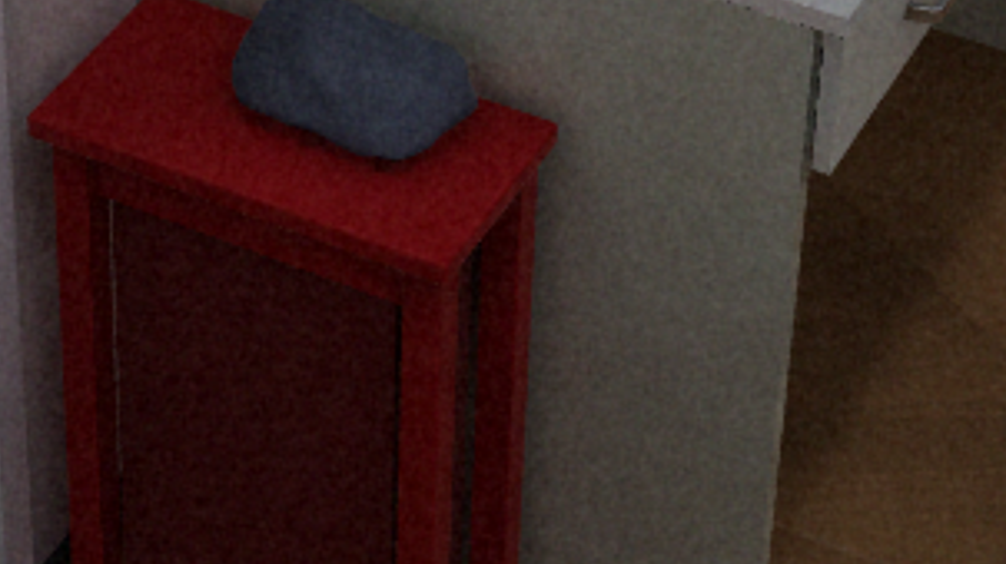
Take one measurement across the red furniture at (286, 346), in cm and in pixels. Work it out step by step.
Physical size: about 36.9 cm
Endpoints: (60, 328), (527, 367)
Size in pixels = sqrt((527 - 60)^2 + (367 - 328)^2) = 469 px
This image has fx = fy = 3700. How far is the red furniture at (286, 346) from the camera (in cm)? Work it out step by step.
Depth = focal length * physical size / size in pixels = 3700 * 36.9 / 469 = 291.1 cm
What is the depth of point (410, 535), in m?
2.842
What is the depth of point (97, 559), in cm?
304.2
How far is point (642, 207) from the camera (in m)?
2.797
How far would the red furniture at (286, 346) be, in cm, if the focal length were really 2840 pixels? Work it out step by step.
Depth = focal length * physical size / size in pixels = 2840 * 36.9 / 469 = 223.4 cm
